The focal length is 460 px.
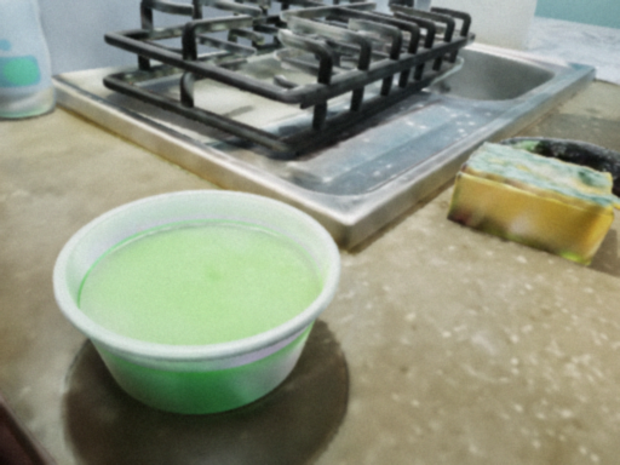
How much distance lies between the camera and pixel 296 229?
0.24 metres

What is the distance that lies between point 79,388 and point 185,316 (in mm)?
57

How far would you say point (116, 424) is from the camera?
0.606ft

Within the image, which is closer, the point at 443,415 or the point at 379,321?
the point at 443,415

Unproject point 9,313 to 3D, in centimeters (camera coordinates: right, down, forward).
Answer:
(-15.0, 4.0, 23.1)

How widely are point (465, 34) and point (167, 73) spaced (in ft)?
1.42

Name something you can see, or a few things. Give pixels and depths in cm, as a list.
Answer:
- black stove grate (426, 53): 55.9 cm

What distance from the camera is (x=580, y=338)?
251 millimetres

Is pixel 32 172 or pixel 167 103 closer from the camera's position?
pixel 32 172

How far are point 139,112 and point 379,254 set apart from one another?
288 mm

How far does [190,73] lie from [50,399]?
11.71 inches

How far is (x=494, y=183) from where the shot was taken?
1.047 ft

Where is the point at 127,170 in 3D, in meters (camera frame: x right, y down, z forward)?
(-0.148, -0.051, 0.374)

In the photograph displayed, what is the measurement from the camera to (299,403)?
20.0 cm

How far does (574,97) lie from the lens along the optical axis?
0.71m

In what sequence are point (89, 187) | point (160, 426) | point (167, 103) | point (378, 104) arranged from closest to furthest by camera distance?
point (160, 426) → point (89, 187) → point (167, 103) → point (378, 104)

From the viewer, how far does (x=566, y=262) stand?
0.31 m

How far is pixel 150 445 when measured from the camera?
179 millimetres
